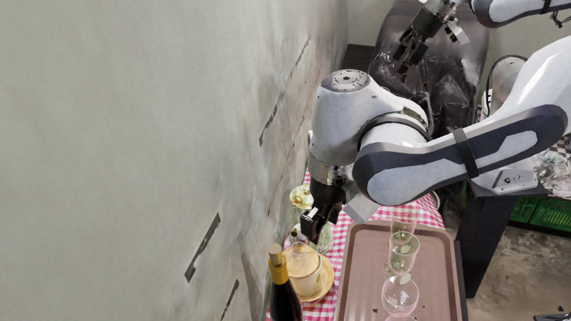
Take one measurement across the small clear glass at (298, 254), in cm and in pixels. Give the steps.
Real span ≈ 6.1 cm
Edge pixels: (298, 241), (298, 266)
Span in pixels = 266 − 241 = 25 px
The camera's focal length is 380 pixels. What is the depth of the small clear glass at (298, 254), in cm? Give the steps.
Depth = focal length × real span ÷ span in pixels = 380 × 6.1 ÷ 25 = 92.7 cm
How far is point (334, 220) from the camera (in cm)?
78.1
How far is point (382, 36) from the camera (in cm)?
161.1
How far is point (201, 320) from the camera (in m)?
0.579
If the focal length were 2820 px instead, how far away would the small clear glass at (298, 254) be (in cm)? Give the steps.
Depth = focal length × real span ÷ span in pixels = 2820 × 6.1 ÷ 25 = 688.1 cm
